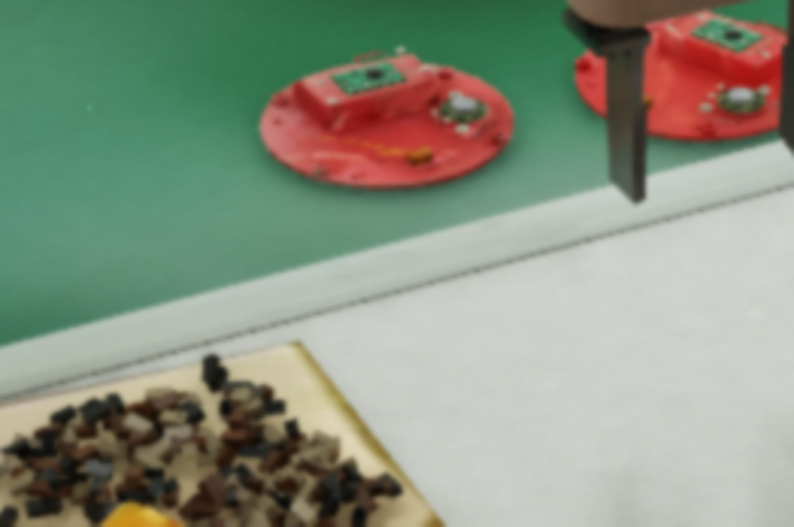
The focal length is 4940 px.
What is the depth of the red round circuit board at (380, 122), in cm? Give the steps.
Physical span: about 12.7 cm
Endpoints: (264, 144), (505, 100)
Span in pixels = sqrt((505 - 264)^2 + (144 - 100)^2) = 245 px
Distance = focal length * physical span / span in pixels = 4940 * 12.7 / 245 = 256.1 cm
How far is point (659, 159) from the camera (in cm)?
247.5
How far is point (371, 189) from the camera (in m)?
2.435
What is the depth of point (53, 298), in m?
2.345
